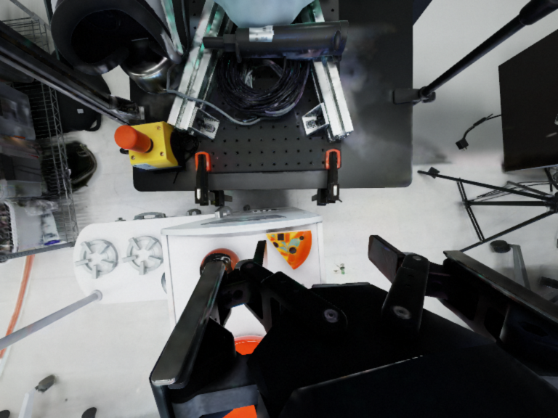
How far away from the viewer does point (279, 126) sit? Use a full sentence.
The camera is separated from point (279, 126) by 37.9 cm.
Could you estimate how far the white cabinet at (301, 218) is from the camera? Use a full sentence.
The estimated depth of the white cabinet at (301, 218) from the camera is 25.9 cm.
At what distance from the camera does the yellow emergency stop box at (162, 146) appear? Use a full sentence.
The yellow emergency stop box at (162, 146) lies at roughly 33.3 cm from the camera.
